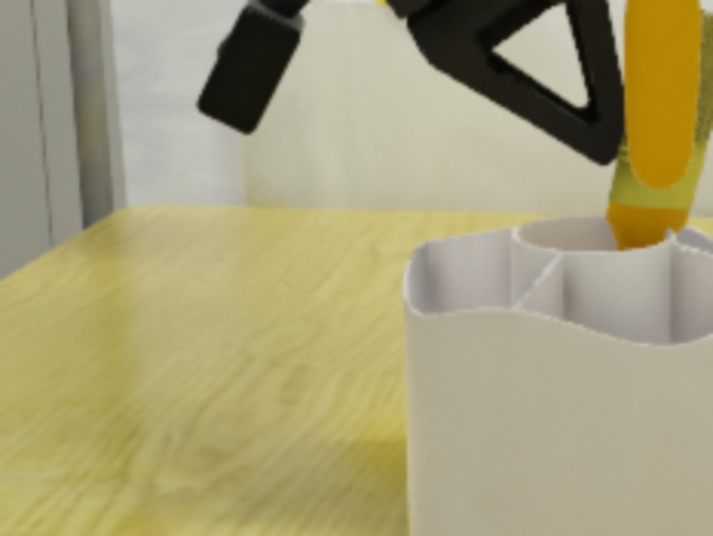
foreground pick, the white divided storage container at pixel (586, 411) vs the spot at pixel (84, 405): The white divided storage container at pixel (586, 411)
distance from camera to the spot at pixel (610, 375): 0.441 m
depth margin the spot at pixel (41, 332) over the spot at pixel (576, 280): 0.330 m
less depth (the spot at pixel (322, 246) vs the spot at pixel (126, 476)): The spot at pixel (126, 476)
the spot at pixel (371, 408) camera depth: 0.676 m
straight-line distance the white divided storage container at pixel (586, 411) to the spot at pixel (126, 476): 0.233 m
